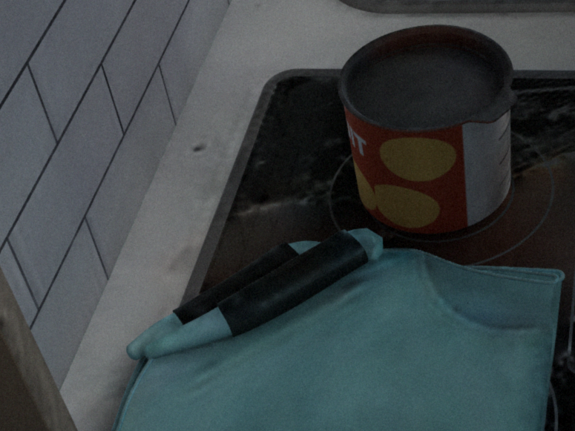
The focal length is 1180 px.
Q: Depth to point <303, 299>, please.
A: 41.4 centimetres
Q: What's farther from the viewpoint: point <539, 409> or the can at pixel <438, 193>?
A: The can at pixel <438, 193>
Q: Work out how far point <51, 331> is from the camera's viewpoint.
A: 43.6 centimetres
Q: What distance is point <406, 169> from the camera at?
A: 44.7 centimetres
